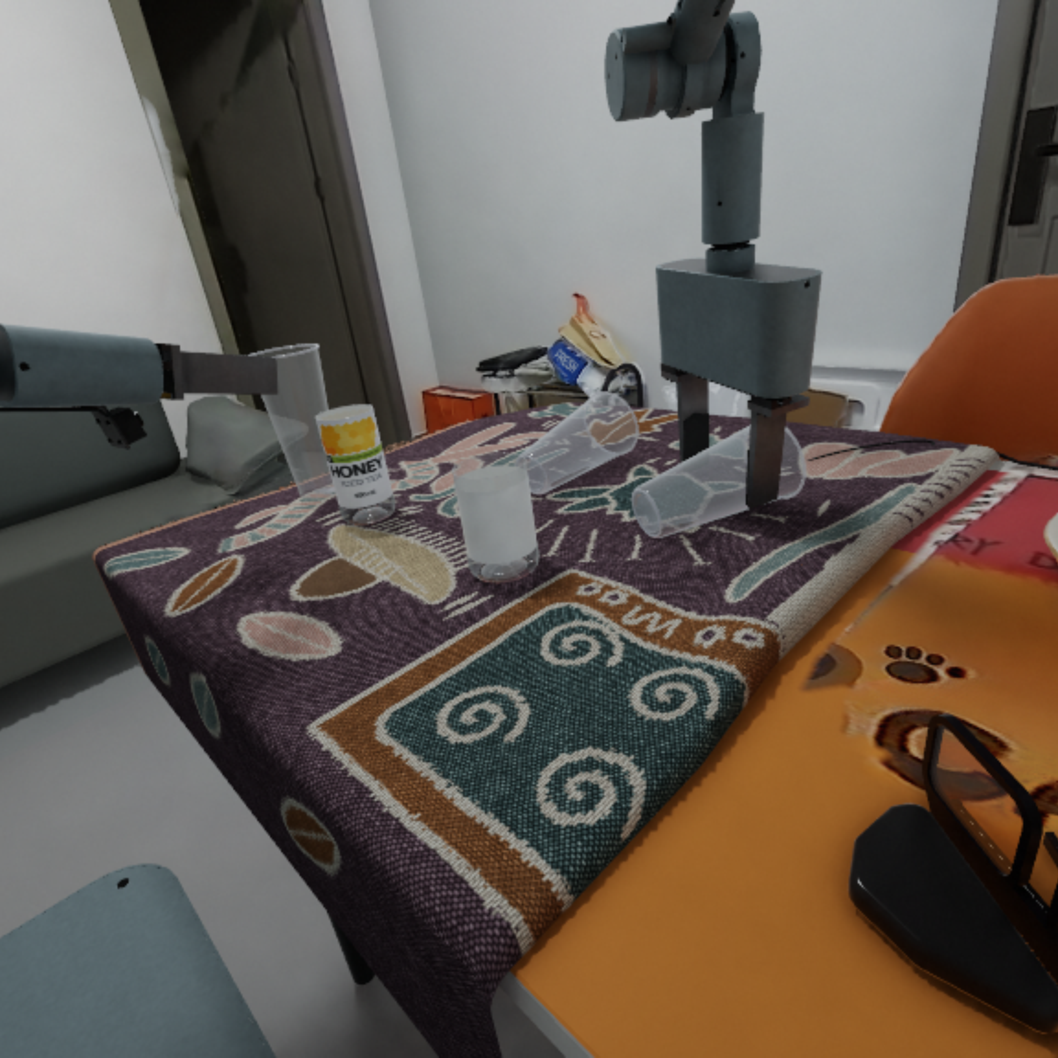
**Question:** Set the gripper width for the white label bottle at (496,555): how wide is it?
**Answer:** 5.7 centimeters.

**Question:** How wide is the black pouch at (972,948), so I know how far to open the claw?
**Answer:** 4.2 centimeters.

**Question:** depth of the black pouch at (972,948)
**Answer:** 23.5 centimeters.

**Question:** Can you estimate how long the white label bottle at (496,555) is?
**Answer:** 10.9 centimeters.

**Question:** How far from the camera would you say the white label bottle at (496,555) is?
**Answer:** 51.8 centimeters.

